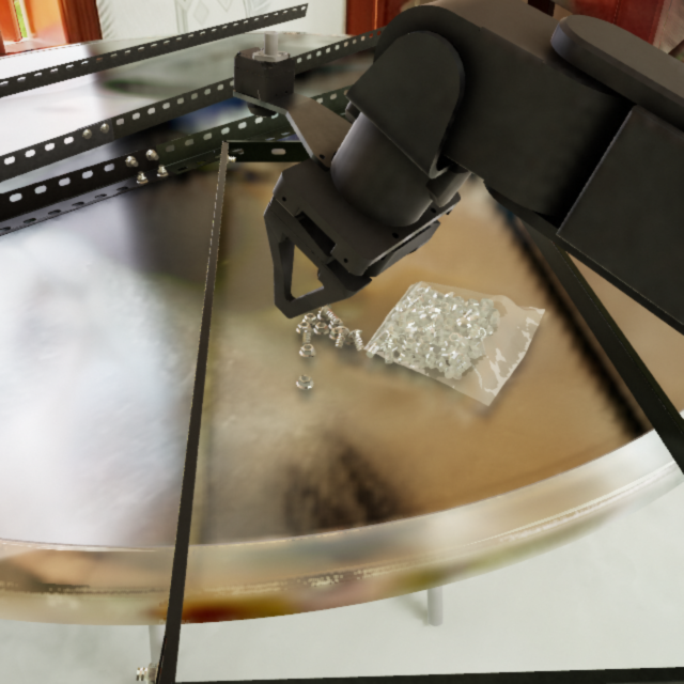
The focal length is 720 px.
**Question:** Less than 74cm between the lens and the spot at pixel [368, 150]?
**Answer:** Yep

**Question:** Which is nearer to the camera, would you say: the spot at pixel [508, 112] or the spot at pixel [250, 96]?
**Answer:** The spot at pixel [508, 112]

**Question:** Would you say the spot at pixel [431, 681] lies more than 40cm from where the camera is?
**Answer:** Nope

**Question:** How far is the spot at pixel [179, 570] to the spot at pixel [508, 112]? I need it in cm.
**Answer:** 24.9cm

